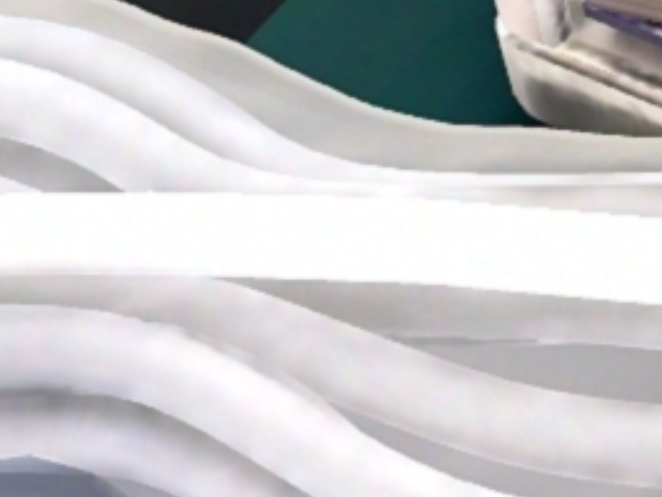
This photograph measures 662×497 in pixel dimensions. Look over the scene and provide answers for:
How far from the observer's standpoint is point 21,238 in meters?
0.772

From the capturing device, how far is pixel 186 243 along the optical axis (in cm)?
76.3

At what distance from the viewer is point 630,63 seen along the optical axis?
0.823 m

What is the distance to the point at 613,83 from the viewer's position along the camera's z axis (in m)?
0.815

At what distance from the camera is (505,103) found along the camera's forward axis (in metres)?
0.837

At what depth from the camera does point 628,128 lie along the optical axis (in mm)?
817

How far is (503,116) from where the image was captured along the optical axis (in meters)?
0.835

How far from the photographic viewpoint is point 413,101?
33.11 inches
